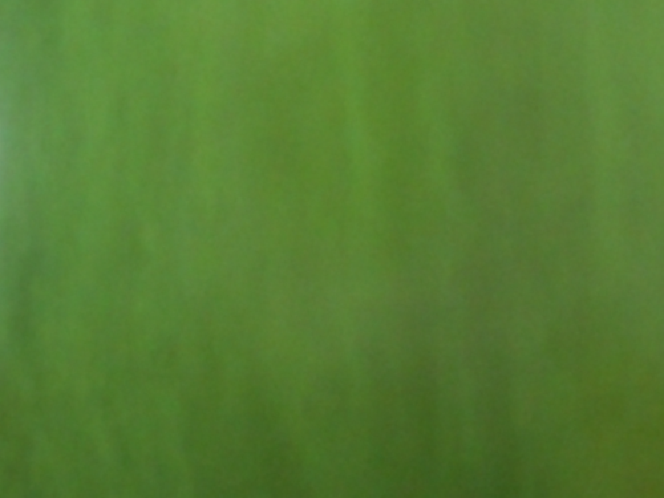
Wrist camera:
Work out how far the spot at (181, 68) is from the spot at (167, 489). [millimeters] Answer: About 25 mm, straight-line.
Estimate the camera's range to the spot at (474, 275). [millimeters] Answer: Close to 44 mm.
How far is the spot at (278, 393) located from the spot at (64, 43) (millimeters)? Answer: ~24 mm
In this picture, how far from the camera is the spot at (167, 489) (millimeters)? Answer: 49 mm, roughly.
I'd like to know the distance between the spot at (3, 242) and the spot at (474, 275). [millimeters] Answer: Around 29 mm.
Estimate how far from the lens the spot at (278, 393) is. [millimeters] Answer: 45 mm.
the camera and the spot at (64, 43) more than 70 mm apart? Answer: No
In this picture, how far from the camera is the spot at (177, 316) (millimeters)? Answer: 45 mm or so.
